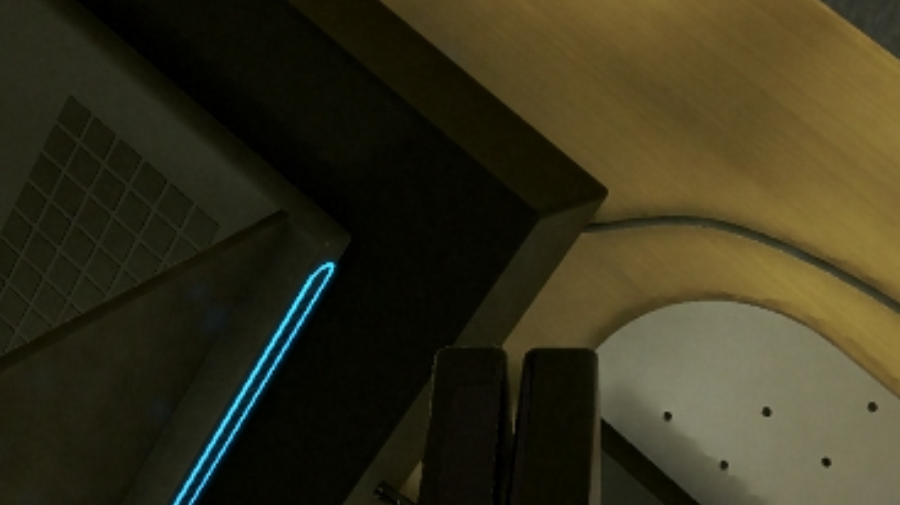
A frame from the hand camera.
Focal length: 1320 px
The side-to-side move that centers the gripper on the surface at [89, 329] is 18 cm to the left.
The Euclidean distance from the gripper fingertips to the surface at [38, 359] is 37 cm.
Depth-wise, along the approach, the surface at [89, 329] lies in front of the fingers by 27 cm.
